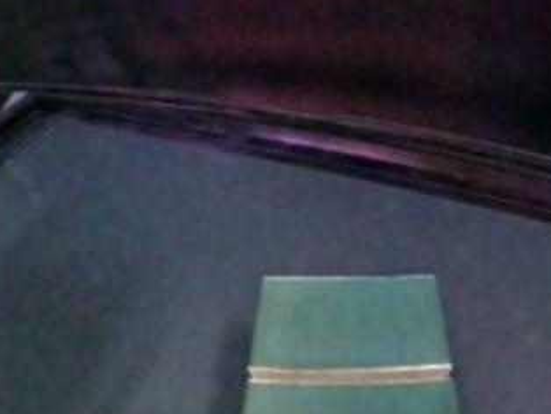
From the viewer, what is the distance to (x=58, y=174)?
0.654 ft

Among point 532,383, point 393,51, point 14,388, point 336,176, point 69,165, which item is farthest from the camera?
point 69,165

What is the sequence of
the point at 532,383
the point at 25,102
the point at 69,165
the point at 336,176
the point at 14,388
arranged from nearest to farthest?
the point at 532,383, the point at 14,388, the point at 336,176, the point at 69,165, the point at 25,102

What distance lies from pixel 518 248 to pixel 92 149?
22.1 centimetres

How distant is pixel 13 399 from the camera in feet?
0.335

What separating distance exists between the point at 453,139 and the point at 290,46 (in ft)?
0.268

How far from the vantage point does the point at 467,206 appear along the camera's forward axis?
0.460 feet

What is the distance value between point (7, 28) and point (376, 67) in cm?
32.1

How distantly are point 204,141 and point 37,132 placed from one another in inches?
6.09

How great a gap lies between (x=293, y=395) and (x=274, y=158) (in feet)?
0.420

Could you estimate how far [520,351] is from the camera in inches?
3.63

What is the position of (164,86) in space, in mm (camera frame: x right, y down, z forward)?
(-70, -72, 227)

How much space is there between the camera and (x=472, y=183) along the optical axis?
0.141 meters

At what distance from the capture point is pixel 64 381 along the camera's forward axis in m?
0.107

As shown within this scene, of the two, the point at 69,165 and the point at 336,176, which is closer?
the point at 336,176

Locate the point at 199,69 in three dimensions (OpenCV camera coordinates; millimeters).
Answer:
(-43, -74, 202)

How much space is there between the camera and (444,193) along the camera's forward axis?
14.4 cm

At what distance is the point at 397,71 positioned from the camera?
0.147 metres

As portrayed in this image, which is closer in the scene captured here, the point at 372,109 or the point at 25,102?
the point at 372,109

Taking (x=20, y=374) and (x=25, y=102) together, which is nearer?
(x=20, y=374)

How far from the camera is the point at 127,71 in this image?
23.2 cm

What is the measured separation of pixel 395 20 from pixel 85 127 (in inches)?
7.96

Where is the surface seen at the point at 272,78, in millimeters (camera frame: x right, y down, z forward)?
(-3, -62, 184)
